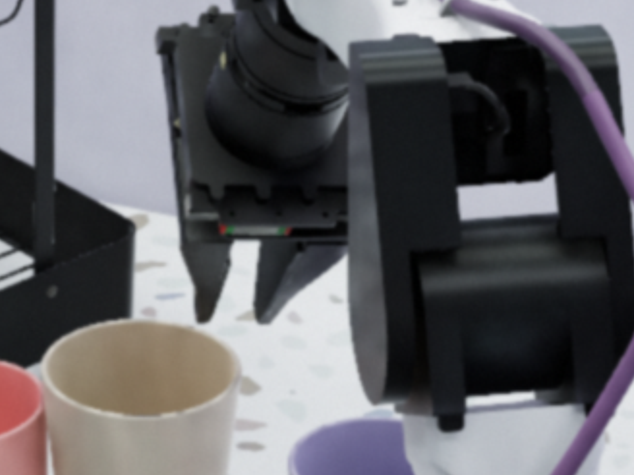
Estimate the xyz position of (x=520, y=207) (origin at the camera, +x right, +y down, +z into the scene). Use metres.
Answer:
(0.104, -0.015, 2.465)

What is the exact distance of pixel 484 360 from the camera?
1671mm

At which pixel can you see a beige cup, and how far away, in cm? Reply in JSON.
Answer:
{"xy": [140, 431], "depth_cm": 207.3}

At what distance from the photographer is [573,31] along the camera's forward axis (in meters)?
1.690

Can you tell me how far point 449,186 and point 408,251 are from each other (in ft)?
0.088

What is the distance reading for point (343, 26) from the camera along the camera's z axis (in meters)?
1.797

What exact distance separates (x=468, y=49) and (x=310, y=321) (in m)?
0.730

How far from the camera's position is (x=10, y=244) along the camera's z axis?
2.425m

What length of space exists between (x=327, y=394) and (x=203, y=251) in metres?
0.334

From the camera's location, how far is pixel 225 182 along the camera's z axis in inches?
79.06

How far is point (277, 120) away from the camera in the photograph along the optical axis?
1.980m

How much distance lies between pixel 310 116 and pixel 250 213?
56mm

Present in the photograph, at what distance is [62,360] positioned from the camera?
6.984 feet

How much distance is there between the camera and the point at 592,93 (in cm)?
164.0

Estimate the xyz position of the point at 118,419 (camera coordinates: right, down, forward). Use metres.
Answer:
(-0.085, 0.078, 2.071)
